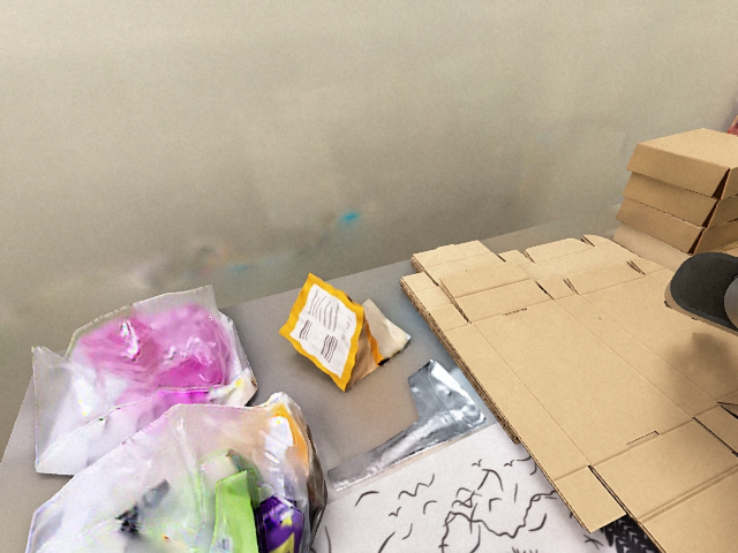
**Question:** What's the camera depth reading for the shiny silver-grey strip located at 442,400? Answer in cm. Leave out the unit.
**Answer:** 38.2

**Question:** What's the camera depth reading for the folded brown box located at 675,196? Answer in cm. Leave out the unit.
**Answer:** 53.1

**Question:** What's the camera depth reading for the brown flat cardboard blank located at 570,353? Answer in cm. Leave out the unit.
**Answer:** 39.8

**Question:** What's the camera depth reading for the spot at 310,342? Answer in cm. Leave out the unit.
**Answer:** 40.5

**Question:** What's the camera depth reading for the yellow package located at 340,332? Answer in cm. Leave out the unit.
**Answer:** 40.4

